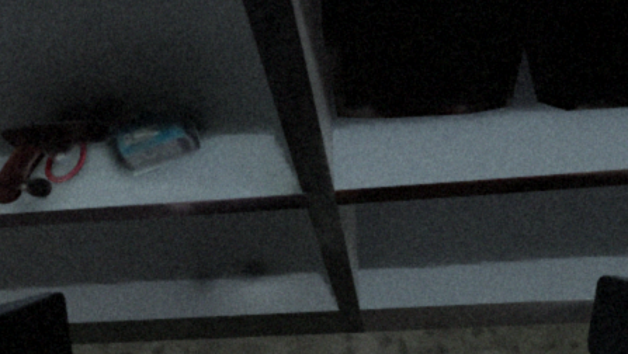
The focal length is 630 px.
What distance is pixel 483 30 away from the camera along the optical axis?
17.38 inches

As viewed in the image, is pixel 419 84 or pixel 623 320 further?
pixel 419 84

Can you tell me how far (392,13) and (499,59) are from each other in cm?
9.0

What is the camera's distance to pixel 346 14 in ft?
1.487

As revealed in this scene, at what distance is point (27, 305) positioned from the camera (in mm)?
91

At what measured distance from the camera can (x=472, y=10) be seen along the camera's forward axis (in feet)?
1.441

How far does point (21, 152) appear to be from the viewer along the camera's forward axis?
56.2cm

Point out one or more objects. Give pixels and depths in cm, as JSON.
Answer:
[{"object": "packet", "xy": [174, 134], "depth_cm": 53.1}]

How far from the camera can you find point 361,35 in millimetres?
450

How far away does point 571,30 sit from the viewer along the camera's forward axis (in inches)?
17.52

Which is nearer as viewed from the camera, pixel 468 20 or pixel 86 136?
pixel 468 20

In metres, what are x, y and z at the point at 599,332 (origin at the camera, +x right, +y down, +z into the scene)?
(0.047, 0.026, 0.106)

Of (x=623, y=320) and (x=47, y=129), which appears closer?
(x=623, y=320)

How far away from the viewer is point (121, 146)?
53.2 centimetres

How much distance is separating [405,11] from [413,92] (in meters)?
0.077

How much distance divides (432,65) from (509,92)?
0.077m

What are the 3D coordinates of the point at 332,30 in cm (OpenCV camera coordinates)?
(1.3, -10.5, 44.9)

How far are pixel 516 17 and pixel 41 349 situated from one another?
407 millimetres
